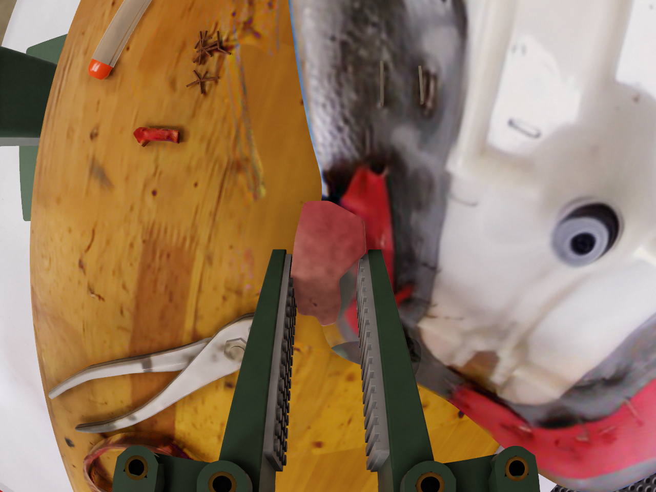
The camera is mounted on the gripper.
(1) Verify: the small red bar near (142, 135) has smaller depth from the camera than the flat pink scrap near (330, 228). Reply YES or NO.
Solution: NO
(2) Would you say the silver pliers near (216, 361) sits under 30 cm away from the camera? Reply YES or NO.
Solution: YES
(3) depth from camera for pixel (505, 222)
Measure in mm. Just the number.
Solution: 87
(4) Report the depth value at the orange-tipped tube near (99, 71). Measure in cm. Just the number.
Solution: 11.9
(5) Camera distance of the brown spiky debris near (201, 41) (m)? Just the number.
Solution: 0.128
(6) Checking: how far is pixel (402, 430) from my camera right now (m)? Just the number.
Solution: 0.067
